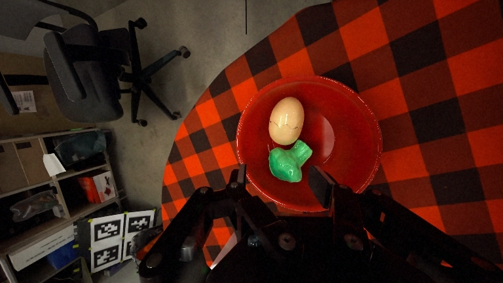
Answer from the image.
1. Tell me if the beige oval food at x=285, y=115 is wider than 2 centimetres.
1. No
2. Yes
2
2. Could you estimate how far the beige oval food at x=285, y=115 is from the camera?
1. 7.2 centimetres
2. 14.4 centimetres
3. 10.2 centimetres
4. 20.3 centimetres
4
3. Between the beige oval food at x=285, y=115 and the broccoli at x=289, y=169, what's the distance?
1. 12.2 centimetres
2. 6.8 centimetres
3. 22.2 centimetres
2
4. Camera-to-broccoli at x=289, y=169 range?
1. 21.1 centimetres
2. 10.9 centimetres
1
